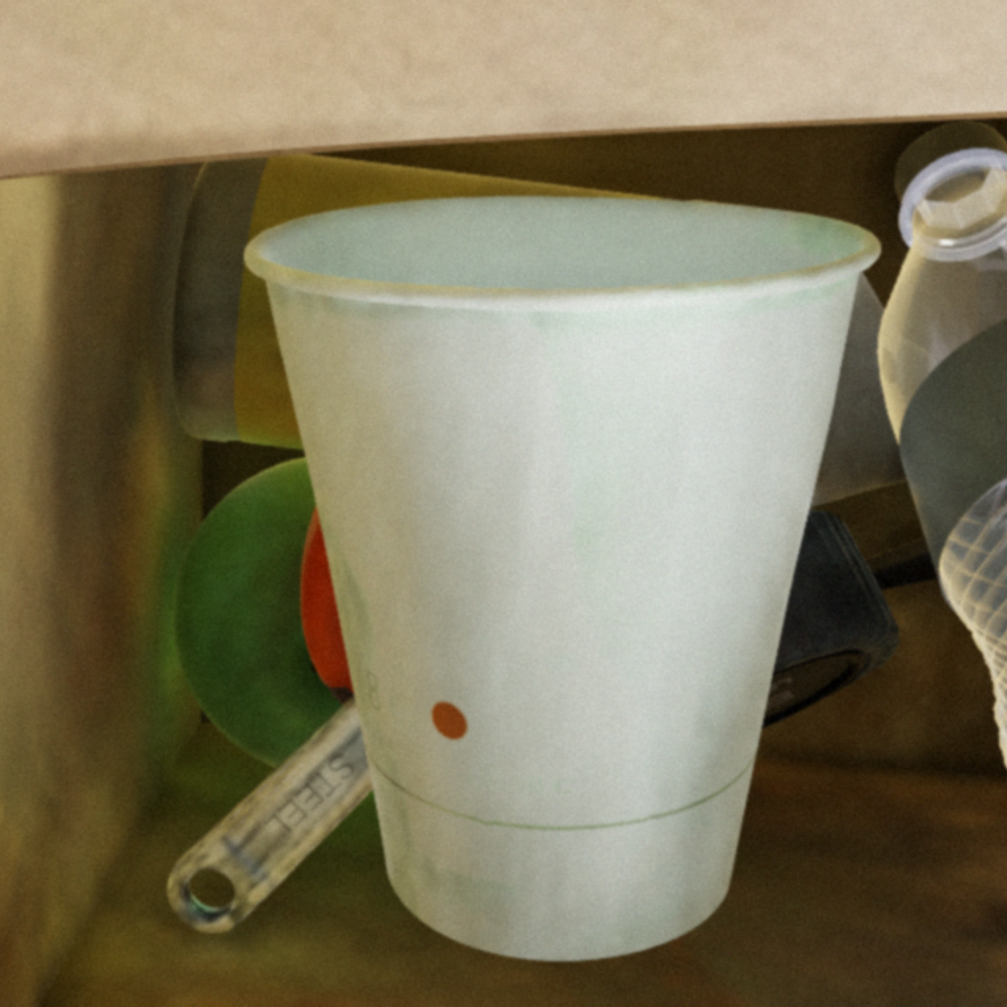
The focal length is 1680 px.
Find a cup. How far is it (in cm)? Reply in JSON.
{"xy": [587, 554], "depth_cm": 23.2}
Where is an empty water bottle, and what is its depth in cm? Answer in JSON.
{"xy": [996, 337], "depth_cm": 31.2}
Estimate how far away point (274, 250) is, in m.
0.27
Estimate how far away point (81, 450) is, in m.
0.29
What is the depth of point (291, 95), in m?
0.18
